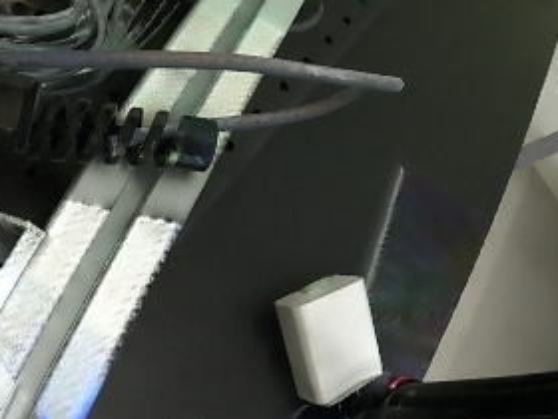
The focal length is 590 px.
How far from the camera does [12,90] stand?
0.16m

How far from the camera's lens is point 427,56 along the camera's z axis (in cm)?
39.4

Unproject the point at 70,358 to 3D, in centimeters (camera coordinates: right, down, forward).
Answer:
(-6.2, 4.5, 16.5)

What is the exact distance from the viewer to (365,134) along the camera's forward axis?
0.34 meters

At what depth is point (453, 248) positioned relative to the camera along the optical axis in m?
0.35

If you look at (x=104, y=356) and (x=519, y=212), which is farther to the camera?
(x=519, y=212)

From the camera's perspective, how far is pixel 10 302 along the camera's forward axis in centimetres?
15.9

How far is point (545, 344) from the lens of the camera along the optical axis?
1.53m

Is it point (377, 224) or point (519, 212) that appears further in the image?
point (519, 212)

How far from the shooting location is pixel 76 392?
0.533 ft

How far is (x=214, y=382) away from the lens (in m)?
0.25

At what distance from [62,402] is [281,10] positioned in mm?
182

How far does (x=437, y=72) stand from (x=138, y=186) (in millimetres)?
265

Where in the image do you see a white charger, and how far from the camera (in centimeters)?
(319, 322), 24.1 centimeters

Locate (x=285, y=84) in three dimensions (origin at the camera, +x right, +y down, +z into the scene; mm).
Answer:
(4, -64, 296)

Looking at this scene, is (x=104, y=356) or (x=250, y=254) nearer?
(x=104, y=356)

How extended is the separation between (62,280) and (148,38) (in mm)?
130

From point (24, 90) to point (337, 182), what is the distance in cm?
18.9
